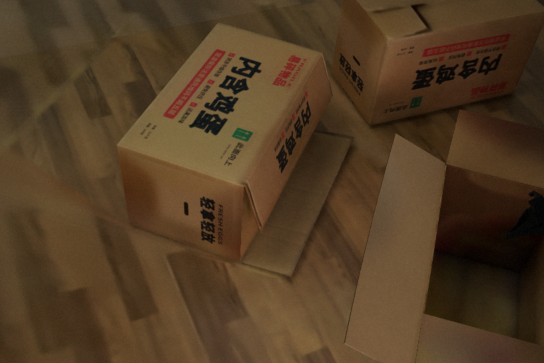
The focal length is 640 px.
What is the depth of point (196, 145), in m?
1.60
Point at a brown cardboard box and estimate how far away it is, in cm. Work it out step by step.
Location: (407, 62)
Edges: (333, 59), (541, 29)
Apparent size = √((541 − 333)² + (59 − 29)²) = 210 px
Actual size ≈ 70.7 cm
Depth = focal length × actual size / apparent size = 640 × 70.7 / 210 = 215.5 cm
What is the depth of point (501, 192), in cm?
160.9
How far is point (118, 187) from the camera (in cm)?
189.7
